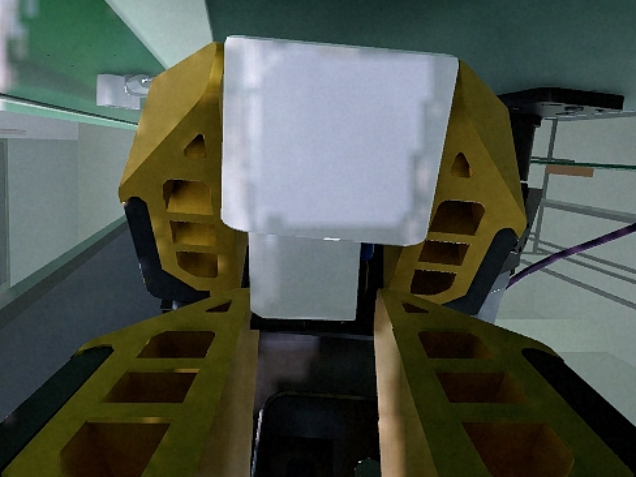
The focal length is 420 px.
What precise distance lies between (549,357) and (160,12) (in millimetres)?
190

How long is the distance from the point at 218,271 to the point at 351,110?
63 millimetres

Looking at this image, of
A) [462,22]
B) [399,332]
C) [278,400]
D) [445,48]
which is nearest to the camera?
[399,332]

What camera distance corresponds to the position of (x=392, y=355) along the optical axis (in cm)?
7.5

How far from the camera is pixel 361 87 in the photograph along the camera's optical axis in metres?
0.063

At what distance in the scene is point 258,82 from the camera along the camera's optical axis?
6.3 centimetres

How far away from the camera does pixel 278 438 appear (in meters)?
0.120

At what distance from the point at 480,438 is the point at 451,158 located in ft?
0.162

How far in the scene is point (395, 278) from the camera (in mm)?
110

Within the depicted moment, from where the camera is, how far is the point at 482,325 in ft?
0.257

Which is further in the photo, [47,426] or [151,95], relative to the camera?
[151,95]

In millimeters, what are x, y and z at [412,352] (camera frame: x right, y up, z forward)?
(15, -18, 69)

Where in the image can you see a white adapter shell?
(308, 121)

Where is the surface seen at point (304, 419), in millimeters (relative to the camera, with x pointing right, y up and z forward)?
(-4, -49, 118)

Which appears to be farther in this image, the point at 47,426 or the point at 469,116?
the point at 469,116

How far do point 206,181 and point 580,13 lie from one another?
15.1 centimetres

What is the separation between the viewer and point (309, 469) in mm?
130

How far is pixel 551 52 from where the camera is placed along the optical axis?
0.663ft
